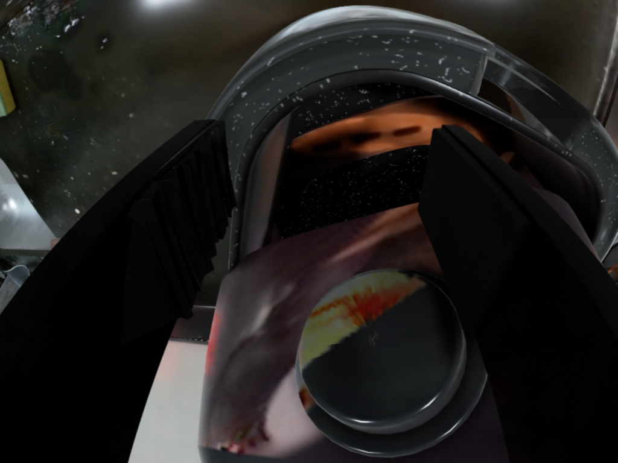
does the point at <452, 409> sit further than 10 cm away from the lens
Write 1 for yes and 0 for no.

0

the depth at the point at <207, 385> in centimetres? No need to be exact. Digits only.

13

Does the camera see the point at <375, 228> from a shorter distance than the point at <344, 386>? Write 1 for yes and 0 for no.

0

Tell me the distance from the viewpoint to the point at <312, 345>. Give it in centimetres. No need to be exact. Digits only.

8

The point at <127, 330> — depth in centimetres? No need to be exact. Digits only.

4

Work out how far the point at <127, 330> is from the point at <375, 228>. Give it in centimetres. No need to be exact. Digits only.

11

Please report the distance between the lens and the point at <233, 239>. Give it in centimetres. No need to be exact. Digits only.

15

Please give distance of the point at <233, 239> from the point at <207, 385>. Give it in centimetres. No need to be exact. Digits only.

8

